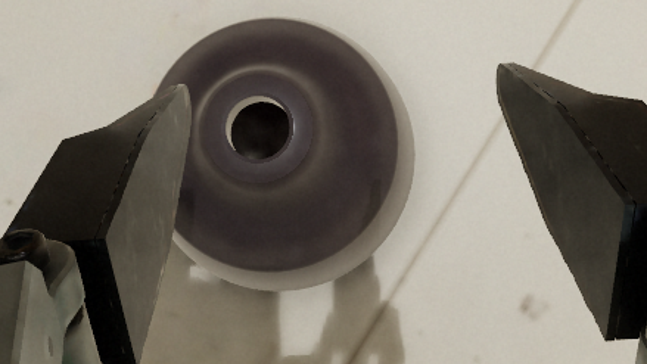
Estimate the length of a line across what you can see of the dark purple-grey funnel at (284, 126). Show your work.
Real span: about 9.9 cm
Opposite edges: (270, 16), (306, 288)
Apparent span = sqrt((306 - 270)^2 + (288 - 16)^2) = 274 px
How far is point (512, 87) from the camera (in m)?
0.129
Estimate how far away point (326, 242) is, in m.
0.247
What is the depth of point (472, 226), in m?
0.293
